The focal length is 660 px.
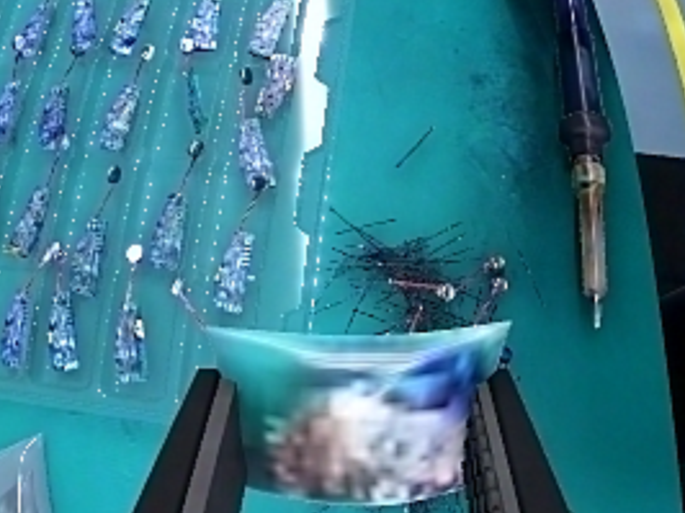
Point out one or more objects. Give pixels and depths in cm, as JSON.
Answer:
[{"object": "dark soldering iron", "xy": [591, 119], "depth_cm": 22.6}, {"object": "small crumpled packet", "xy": [395, 411], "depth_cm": 10.4}]

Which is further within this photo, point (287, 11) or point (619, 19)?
point (619, 19)

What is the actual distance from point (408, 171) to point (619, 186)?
0.276 feet

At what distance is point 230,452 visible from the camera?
101mm

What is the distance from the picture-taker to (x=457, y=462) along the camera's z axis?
0.368 ft

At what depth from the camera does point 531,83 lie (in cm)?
25.4

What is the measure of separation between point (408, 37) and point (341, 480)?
7.81 inches

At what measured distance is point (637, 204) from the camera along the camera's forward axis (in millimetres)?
240

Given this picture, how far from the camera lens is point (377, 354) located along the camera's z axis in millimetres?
106

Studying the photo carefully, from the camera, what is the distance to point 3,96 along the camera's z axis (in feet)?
0.81

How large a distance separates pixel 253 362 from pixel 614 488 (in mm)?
167

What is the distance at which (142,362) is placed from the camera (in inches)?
8.61

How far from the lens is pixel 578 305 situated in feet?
0.75

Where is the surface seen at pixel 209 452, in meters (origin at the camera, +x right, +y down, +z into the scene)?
(-0.020, 0.028, 0.092)

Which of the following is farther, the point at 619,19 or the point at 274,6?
the point at 619,19

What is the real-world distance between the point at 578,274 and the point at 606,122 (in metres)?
0.06

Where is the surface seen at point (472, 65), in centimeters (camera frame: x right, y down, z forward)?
(5.2, -7.8, 25.5)
